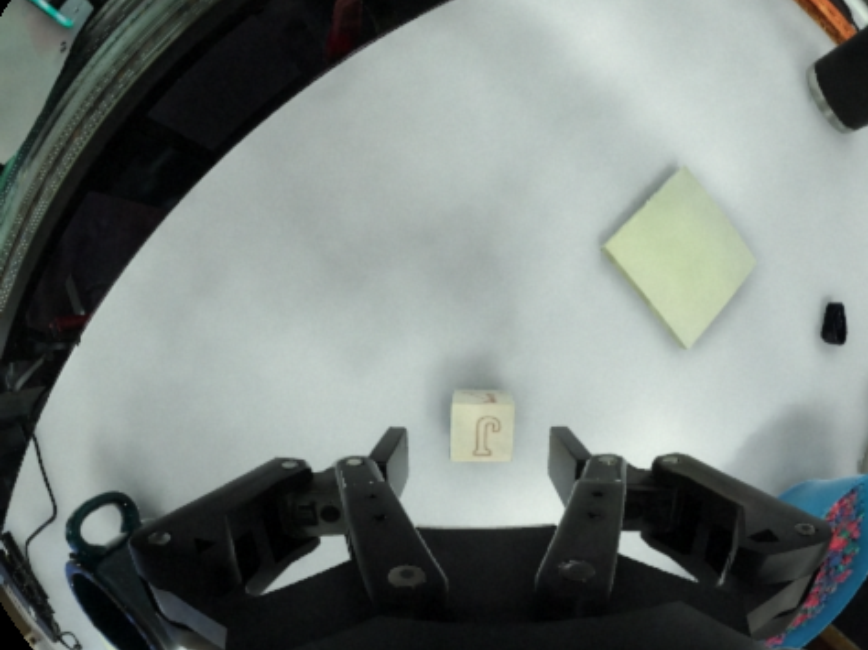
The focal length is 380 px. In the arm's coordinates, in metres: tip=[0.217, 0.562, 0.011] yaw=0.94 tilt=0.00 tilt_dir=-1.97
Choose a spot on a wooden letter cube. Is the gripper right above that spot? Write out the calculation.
Wooden letter cube: pixel (486, 440)
Going straight down, the gripper lands at: (477, 429)
Offset right in the image ≈ 0.005 m
Offset up in the image ≈ -0.005 m
Image right, in the arm's axes = (cos(yaw), sin(yaw)) = (cos(0.94), sin(0.94)) = (0.590, 0.808)
Image up, in the arm's axes = (-sin(yaw), cos(yaw)) = (-0.808, 0.590)
Move = offset right × image right + offset up × image up = 0.005 × (0.590, 0.808) + (-0.005) × (-0.808, 0.590) = (0.007, 0.001) m
Goal = tip + move = (0.217, 0.562) + (0.007, 0.001) = (0.224, 0.563) m
Length of the move = √(0.007² + 0.001²) = 0.007 m
Lined up (within 0.02 m)? 0.007 < 0.02, so yes
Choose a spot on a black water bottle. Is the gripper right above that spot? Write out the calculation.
Black water bottle: pixel (830, 79)
Going straight down, the gripper lands at: (477, 429)
Offset right in the image ≈ 0.291 m
Offset up in the image ≈ 0.241 m
Image right, in the arm's axes = (cos(yaw), sin(yaw)) = (cos(0.94), sin(0.94)) = (0.590, 0.808)
Image up, in the arm's axes = (-sin(yaw), cos(yaw)) = (-0.808, 0.590)
Move = offset right × image right + offset up × image up = 0.291 × (0.590, 0.808) + 0.241 × (-0.808, 0.590) = (-0.023, 0.377) m
Goal = tip + move = (0.217, 0.562) + (-0.023, 0.377) = (0.194, 0.939) m
Length of the move = √((-0.023)² + 0.377²) = 0.378 m
Lined up (within 0.02 m)? 0.378 ≥ 0.02, so no
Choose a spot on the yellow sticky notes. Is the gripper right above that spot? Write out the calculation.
Yellow sticky notes: pixel (669, 270)
Going straight down, the gripper lands at: (477, 429)
Offset right in the image ≈ 0.108 m
Offset up in the image ≈ 0.076 m
Image right, in the arm's axes = (cos(yaw), sin(yaw)) = (cos(0.94), sin(0.94)) = (0.590, 0.808)
Image up, in the arm's axes = (-sin(yaw), cos(yaw)) = (-0.808, 0.590)
Move = offset right × image right + offset up × image up = 0.108 × (0.590, 0.808) + 0.076 × (-0.808, 0.590) = (0.002, 0.132) m
Goal = tip + move = (0.217, 0.562) + (0.002, 0.132) = (0.219, 0.694) m
Length of the move = √(0.002² + 0.132²) = 0.132 m
Lined up (within 0.02 m)? 0.132 ≥ 0.02, so no
